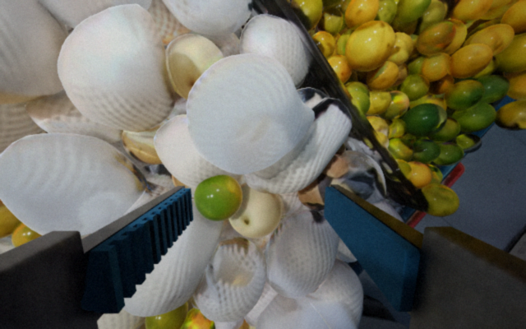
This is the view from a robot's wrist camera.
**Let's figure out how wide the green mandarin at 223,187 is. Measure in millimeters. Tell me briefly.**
Something like 54 mm.

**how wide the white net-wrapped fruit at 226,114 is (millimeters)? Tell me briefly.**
Roughly 88 mm.

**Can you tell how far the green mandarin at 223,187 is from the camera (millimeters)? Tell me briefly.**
Around 196 mm.

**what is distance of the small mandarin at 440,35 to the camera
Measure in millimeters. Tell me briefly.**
The depth is 276 mm.

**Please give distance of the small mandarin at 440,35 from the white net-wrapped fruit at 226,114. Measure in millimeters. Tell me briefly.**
Estimated: 378 mm.

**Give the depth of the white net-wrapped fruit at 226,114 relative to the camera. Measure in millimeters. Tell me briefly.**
It's roughly 118 mm from the lens.

